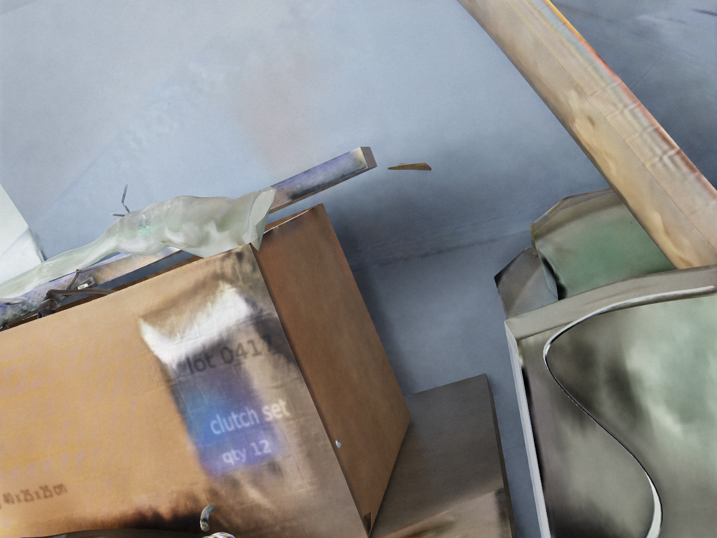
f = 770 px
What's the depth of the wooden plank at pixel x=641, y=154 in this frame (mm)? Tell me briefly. It's roughly 629 millimetres from the lens.
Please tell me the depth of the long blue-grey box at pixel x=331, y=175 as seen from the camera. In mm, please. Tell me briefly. It's 754 millimetres away.
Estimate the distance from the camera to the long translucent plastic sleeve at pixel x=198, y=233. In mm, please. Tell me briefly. Close to 709 millimetres.
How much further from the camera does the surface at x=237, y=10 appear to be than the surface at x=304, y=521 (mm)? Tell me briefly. 278 millimetres more distance.
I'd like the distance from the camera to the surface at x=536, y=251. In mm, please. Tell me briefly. Estimated at 813 millimetres.
